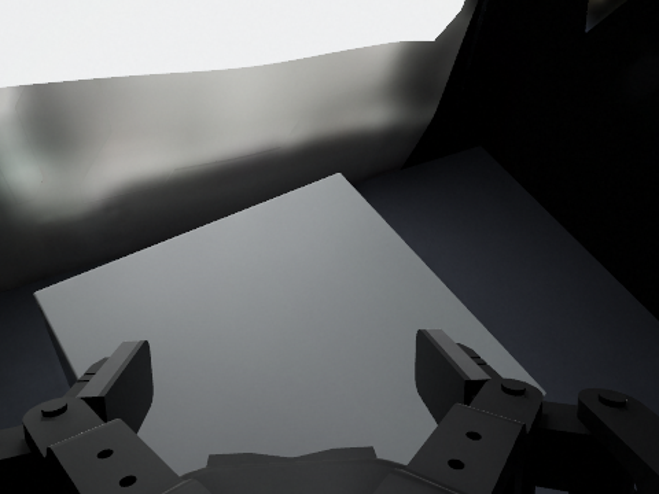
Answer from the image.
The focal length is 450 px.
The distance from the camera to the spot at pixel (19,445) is 0.088 metres.
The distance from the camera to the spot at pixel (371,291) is 0.323 metres.
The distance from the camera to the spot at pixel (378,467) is 0.078 metres.
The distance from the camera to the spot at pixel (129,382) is 0.117 metres.
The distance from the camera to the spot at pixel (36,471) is 0.087 metres.
